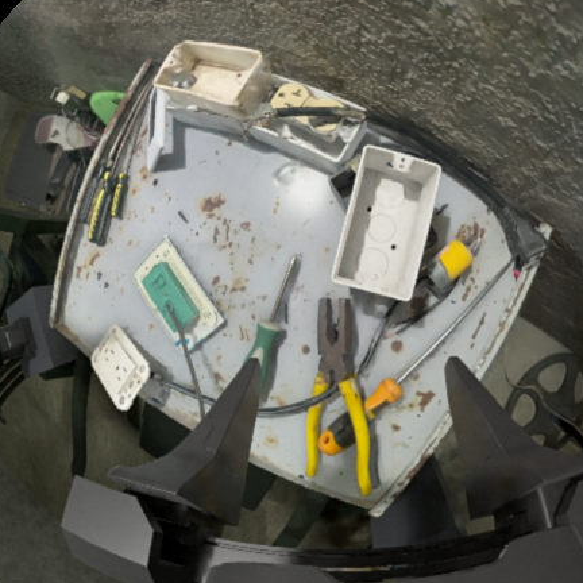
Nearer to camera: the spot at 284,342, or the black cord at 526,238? The black cord at 526,238
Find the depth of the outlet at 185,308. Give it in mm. 308 mm
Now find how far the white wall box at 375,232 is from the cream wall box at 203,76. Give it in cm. 24.4 cm
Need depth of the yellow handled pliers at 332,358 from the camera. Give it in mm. 284 mm
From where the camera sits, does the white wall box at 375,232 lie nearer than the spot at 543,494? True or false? False
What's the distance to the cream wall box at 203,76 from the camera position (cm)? 25.5 cm
